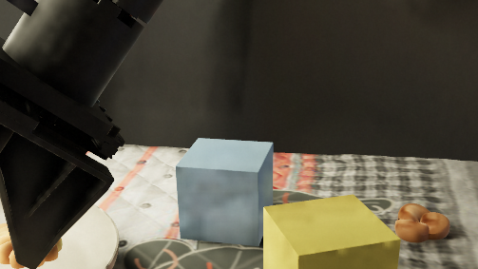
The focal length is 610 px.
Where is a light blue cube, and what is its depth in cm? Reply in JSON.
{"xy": [228, 175], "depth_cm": 42.8}
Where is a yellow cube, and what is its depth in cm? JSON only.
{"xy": [353, 265], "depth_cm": 33.6}
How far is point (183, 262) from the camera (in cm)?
43.1
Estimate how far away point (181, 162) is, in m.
0.44
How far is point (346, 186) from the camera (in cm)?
54.0
